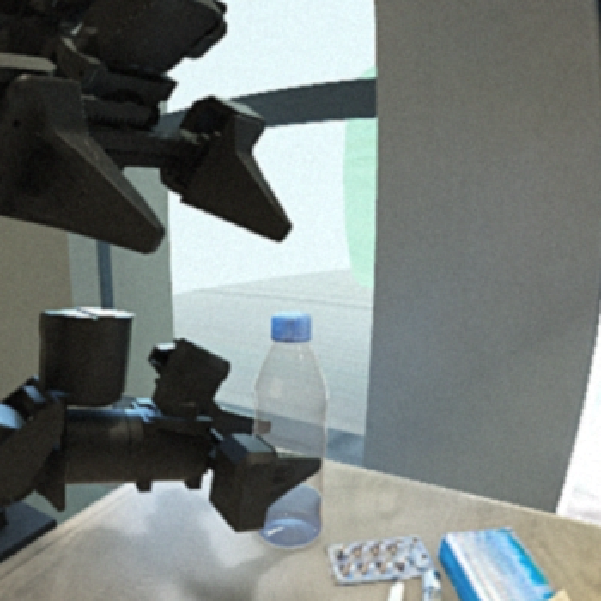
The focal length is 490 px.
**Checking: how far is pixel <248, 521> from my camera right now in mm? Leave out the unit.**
305

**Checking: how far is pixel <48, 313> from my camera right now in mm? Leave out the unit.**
301

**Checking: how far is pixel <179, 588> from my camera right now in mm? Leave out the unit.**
351

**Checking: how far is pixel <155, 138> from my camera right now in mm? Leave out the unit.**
237

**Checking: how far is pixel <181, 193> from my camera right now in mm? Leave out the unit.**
288

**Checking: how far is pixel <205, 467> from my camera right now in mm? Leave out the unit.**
356

